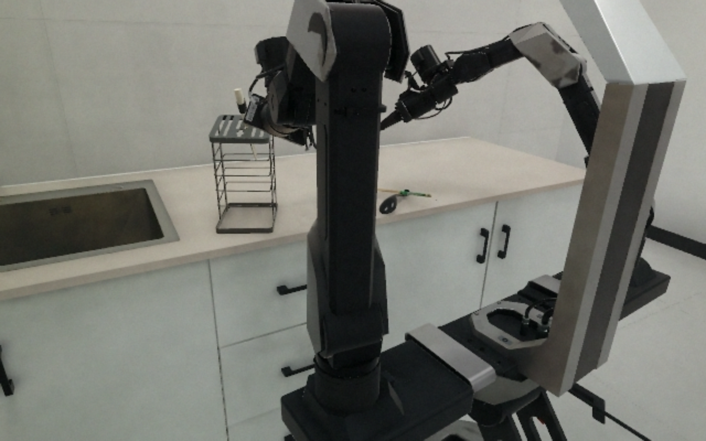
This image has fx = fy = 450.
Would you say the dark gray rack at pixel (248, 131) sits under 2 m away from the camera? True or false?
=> True
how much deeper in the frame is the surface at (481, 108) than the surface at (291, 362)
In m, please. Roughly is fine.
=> About 0.78 m further away.
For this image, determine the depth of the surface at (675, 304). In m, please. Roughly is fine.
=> I'd say 2.21 m.
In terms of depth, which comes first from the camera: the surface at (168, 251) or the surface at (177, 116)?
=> I'd say the surface at (168, 251).
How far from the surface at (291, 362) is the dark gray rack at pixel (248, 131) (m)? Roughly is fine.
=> Roughly 0.55 m.
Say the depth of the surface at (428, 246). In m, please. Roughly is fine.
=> Its depth is about 1.17 m.
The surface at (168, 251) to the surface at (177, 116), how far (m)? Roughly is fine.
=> 0.60 m or so.
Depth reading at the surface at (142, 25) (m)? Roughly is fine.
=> Somewhere near 1.19 m.
